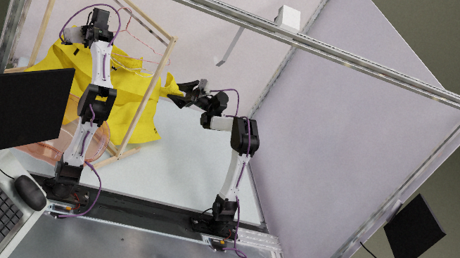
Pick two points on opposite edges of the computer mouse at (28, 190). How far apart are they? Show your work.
Physical span ~ 10.1 cm
Edge pixels: (16, 178), (44, 206)
Span in pixels = sqrt((44 - 16)**2 + (206 - 178)**2) = 40 px
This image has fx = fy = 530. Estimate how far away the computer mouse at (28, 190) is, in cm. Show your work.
Distance = focal length * physical span / span in pixels = 530 * 10.1 / 40 = 133.8 cm
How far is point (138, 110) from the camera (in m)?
2.00
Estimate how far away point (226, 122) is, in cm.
207.3
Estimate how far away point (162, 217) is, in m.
2.03
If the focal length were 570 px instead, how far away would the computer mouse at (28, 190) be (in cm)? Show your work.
Distance = focal length * physical span / span in pixels = 570 * 10.1 / 40 = 143.9 cm
